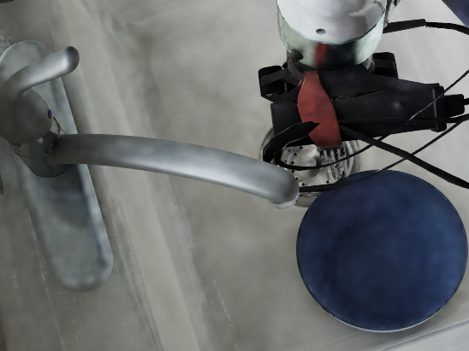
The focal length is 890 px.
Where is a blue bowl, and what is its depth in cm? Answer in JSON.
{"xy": [397, 248], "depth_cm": 94.5}
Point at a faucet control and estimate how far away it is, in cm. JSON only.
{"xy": [32, 114], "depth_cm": 69.8}
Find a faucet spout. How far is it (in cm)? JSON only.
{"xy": [161, 151], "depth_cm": 66.5}
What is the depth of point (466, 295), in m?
0.92
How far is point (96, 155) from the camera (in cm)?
70.6
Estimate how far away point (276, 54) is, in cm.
105.1
